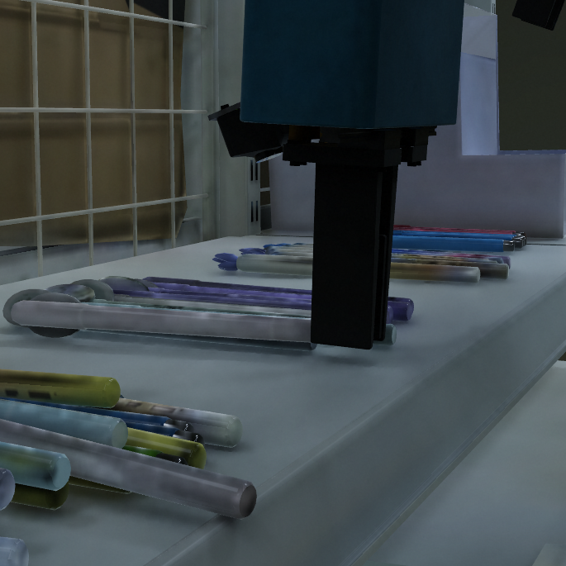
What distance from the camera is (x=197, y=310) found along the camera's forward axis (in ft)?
1.799

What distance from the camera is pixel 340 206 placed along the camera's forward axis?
46.1cm

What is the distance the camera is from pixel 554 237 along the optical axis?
0.959 meters

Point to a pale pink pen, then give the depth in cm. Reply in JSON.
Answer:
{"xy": [45, 312], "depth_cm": 52.0}

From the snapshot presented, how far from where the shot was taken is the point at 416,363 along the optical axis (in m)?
0.475

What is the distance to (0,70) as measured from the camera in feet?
2.391

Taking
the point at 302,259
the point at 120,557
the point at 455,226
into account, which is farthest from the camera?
the point at 455,226

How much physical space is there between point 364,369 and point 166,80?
0.514 metres

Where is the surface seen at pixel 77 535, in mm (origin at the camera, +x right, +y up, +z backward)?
(-46, -57, -280)

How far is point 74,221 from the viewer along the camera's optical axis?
0.815 meters

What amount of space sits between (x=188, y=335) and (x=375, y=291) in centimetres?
9.1

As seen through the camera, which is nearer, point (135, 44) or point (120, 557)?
point (120, 557)

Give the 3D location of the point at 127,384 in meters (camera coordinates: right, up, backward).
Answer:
(-0.055, -0.036, -0.439)

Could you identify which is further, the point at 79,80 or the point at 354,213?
the point at 79,80

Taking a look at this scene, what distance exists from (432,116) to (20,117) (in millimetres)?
349

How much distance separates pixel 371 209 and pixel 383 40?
7.5 centimetres

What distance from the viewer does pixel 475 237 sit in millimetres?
889
